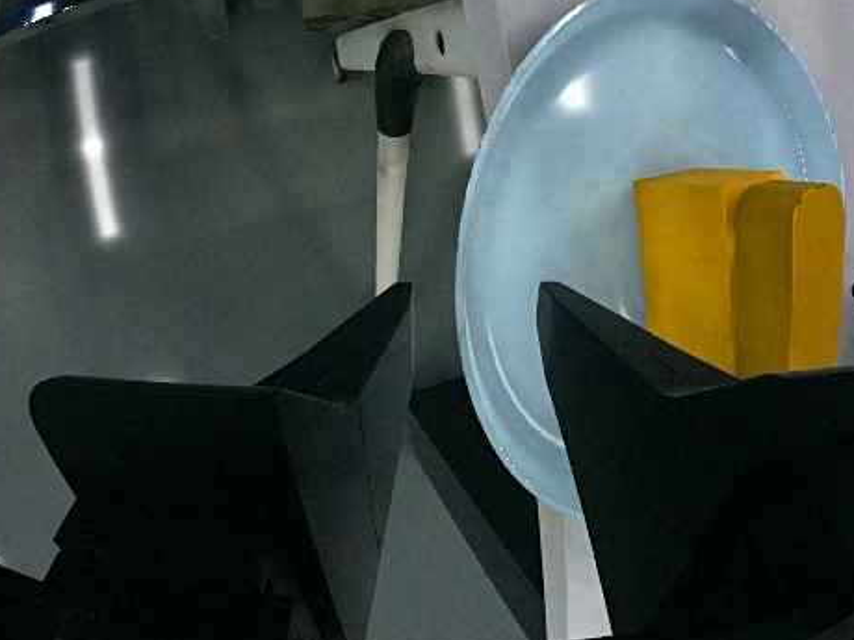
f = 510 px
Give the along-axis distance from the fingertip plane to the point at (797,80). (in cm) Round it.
roughly 7cm
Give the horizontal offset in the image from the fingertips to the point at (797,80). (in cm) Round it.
right by 13cm
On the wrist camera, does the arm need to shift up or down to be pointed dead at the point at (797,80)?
up
